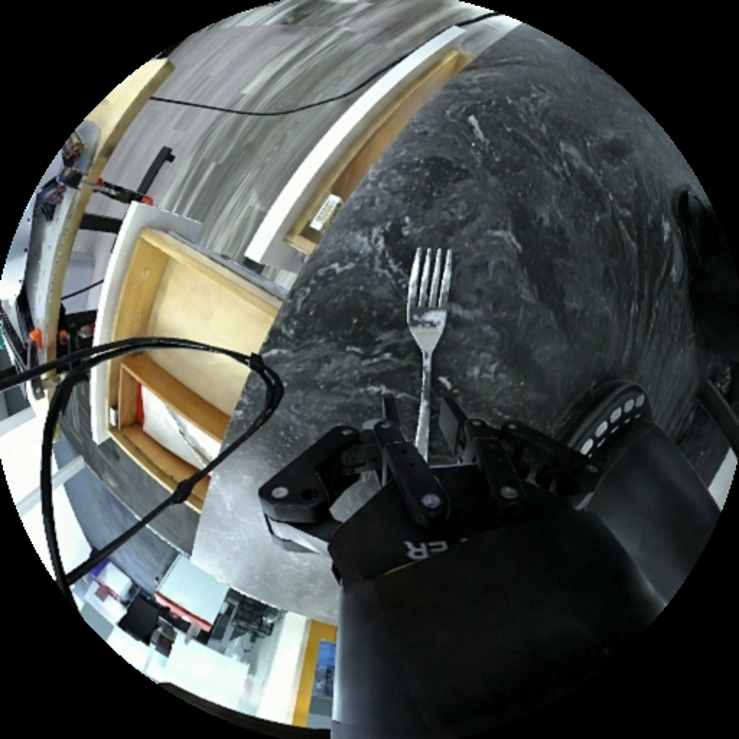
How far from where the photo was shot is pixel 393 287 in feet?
0.556

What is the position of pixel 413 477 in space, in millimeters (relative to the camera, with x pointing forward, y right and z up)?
(78, 14, -34)

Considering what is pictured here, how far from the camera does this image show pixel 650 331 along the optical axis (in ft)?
0.536

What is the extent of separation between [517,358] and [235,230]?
119.3 centimetres

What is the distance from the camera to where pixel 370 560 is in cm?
5.4

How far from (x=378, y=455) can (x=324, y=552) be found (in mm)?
57

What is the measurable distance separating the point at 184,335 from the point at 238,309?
0.114 m

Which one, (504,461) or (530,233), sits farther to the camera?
(530,233)

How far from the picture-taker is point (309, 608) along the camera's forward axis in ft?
0.959

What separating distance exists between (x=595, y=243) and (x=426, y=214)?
158mm

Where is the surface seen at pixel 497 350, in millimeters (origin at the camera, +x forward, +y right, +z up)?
(178, 95, 14)

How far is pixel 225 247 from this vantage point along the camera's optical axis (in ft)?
3.130

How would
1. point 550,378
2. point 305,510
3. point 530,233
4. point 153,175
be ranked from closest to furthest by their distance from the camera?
1. point 305,510
2. point 530,233
3. point 550,378
4. point 153,175

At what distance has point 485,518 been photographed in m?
0.064

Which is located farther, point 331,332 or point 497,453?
point 331,332

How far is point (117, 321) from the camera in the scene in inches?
10.03

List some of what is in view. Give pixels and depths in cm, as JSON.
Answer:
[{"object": "white paper", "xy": [160, 423], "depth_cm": 36.5}, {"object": "silver fork", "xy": [417, 318], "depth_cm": 17.2}, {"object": "wooden tray", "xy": [129, 391], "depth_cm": 32.4}]

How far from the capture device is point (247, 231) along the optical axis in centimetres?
93.6
